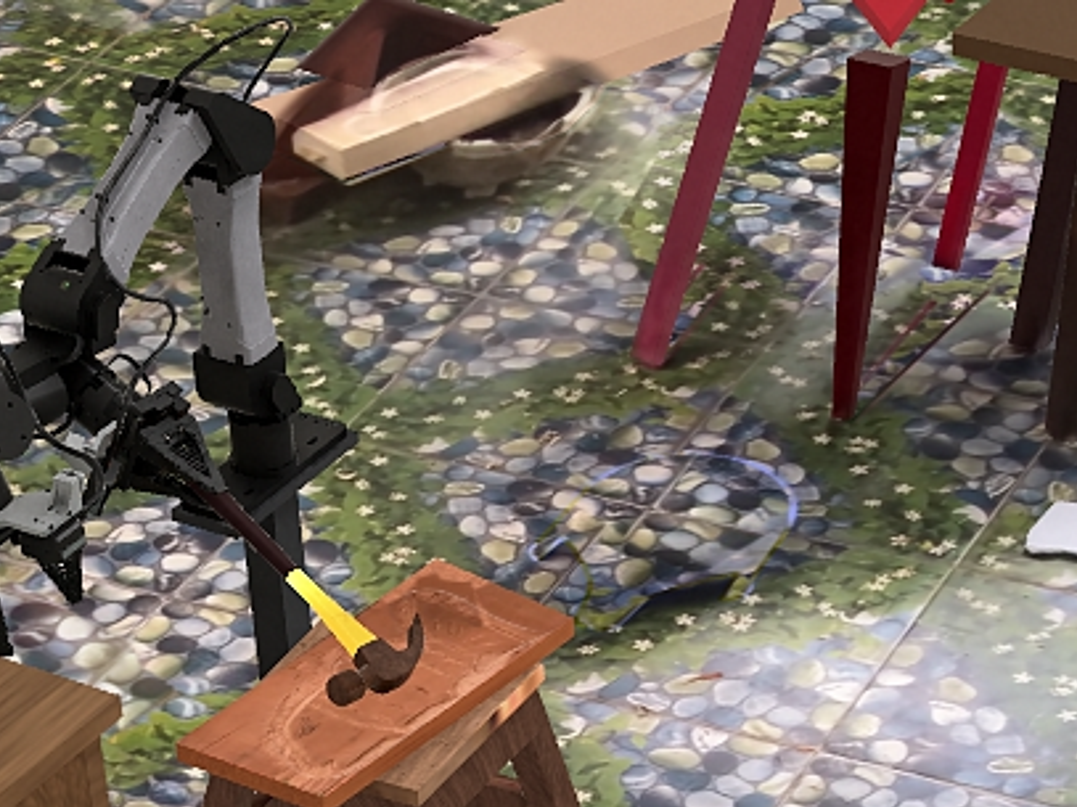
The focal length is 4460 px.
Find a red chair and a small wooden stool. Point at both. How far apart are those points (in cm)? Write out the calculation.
Red chair: at (858, 257), depth ≈ 519.7 cm
Small wooden stool: at (496, 723), depth ≈ 407.6 cm
Gap in the image plane ≈ 67.2 cm
Depth gap = 519.7 - 407.6 = 112.1 cm
Straight-line distance = sqrt(gap in the image plane^2 + depth gap^2) = sqrt(67.2^2 + 112.1^2) = 130.7 cm
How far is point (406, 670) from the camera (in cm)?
399.2
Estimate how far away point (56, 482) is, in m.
3.600
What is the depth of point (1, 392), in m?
3.550
